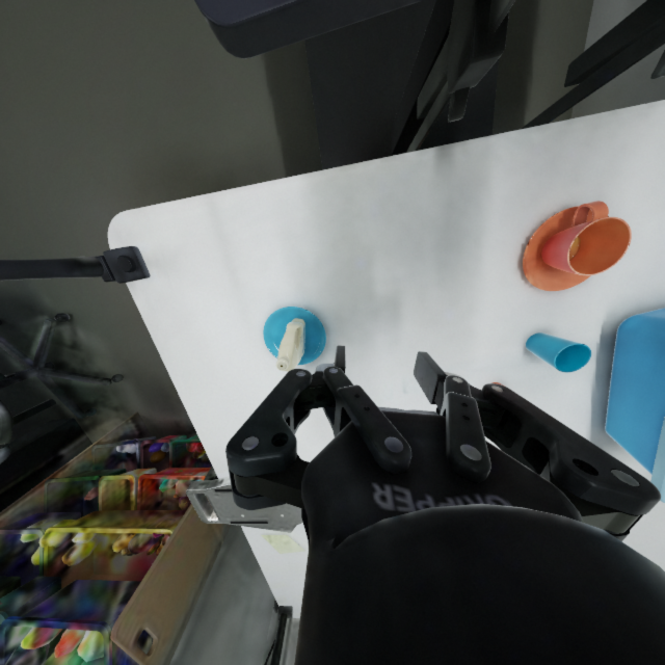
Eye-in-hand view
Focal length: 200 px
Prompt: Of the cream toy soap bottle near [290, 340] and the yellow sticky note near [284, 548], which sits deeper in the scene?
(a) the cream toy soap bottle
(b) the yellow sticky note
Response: (b)

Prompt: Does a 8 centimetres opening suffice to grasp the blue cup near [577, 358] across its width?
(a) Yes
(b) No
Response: (a)

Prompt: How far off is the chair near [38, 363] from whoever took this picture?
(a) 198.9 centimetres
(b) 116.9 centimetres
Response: (b)

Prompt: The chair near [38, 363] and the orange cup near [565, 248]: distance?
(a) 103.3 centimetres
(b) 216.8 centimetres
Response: (b)

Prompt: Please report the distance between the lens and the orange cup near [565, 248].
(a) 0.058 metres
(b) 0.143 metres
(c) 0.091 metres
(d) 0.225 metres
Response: (d)

